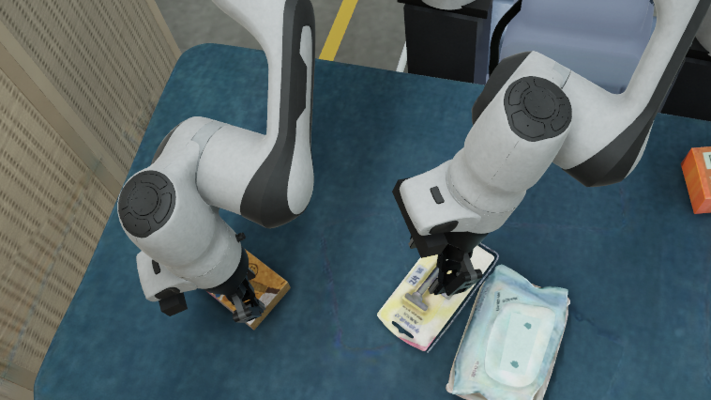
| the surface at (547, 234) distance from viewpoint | 1.16 metres. |
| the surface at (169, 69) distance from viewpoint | 2.16 metres. |
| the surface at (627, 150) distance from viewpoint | 0.77 metres. |
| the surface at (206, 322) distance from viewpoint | 1.15 metres. |
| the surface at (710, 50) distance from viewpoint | 1.24 metres. |
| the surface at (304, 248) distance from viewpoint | 1.19 metres. |
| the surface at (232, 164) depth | 0.81 metres. |
